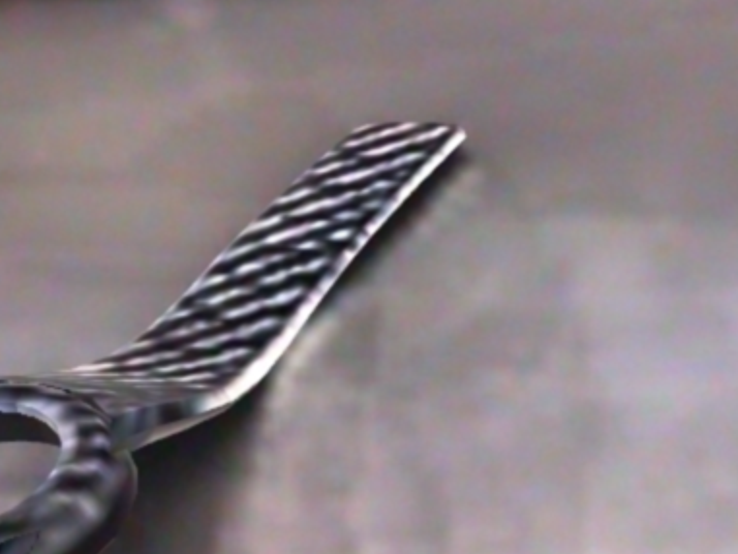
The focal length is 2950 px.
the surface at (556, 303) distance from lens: 367mm
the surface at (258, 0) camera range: 476mm
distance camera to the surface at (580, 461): 335mm
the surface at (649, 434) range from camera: 336mm
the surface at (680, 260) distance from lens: 369mm
